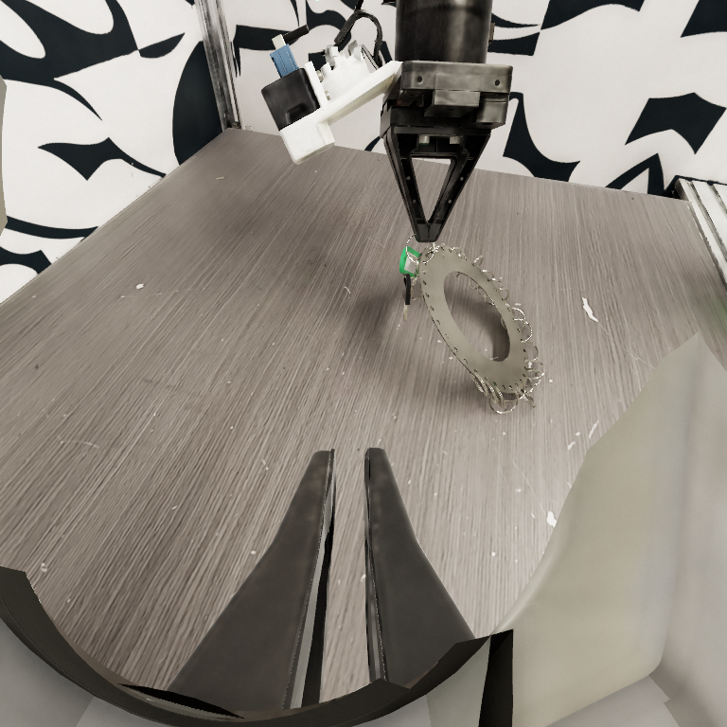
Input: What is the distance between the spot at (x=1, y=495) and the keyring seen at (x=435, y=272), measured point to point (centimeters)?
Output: 34.5
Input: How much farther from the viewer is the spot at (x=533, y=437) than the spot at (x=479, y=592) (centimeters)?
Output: 6.9
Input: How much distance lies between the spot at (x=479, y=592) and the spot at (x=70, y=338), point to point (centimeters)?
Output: 38.9
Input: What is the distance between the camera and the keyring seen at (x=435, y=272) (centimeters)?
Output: 31.4
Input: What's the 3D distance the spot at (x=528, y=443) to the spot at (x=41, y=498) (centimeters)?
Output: 34.7
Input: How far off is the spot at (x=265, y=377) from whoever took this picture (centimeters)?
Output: 33.6
